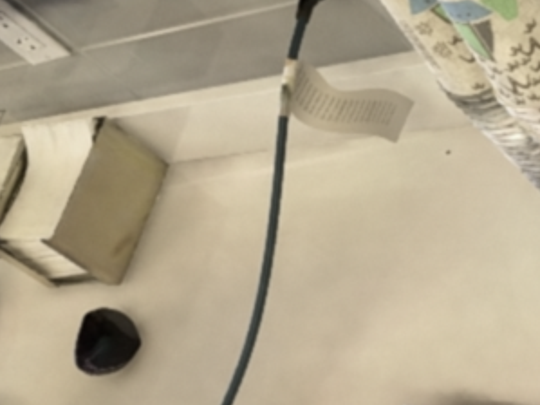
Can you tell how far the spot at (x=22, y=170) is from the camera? 1.65 m
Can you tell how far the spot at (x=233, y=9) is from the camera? 1.31 m
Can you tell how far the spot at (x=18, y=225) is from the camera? 1.59 m
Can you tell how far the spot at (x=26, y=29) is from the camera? 1.47 m
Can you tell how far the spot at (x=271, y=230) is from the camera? 1.16 m
